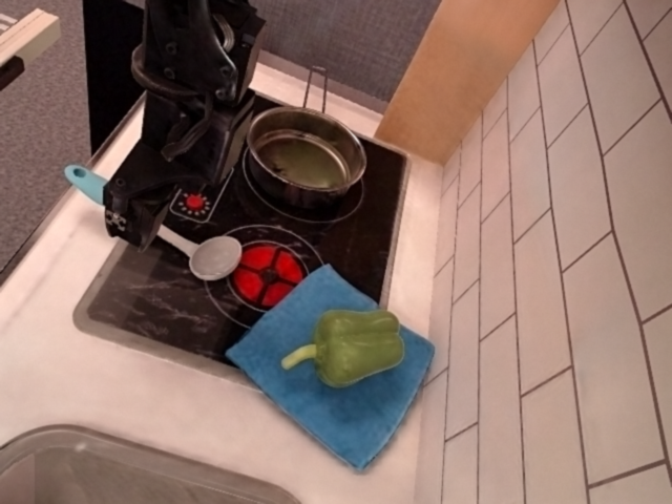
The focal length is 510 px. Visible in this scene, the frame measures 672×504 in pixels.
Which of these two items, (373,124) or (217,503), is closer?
(217,503)

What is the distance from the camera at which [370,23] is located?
1.792 ft

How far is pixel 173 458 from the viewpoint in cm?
27.6

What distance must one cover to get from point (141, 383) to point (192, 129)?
0.16 metres

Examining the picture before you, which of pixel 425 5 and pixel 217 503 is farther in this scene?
pixel 425 5

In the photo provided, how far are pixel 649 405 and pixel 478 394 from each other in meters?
0.12

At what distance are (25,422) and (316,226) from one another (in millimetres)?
232

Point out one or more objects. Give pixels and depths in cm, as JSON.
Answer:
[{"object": "green bell pepper", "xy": [353, 359], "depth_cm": 29.6}, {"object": "scoop", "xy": [225, 259], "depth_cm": 35.7}, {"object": "silver metal pan", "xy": [307, 148], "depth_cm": 45.6}]

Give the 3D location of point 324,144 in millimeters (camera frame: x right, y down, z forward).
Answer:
(-10, -98, 464)

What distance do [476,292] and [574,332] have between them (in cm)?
11.3

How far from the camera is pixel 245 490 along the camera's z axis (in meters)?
0.28

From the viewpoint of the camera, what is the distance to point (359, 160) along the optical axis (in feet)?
1.41

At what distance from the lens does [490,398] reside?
10.58 inches

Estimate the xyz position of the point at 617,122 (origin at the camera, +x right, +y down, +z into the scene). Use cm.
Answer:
(13.8, -6.3, 24.9)

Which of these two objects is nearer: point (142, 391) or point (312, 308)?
point (142, 391)

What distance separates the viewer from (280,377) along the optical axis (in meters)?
0.32

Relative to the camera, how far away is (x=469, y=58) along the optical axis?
0.42 meters

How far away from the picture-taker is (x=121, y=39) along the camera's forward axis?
61.3 centimetres
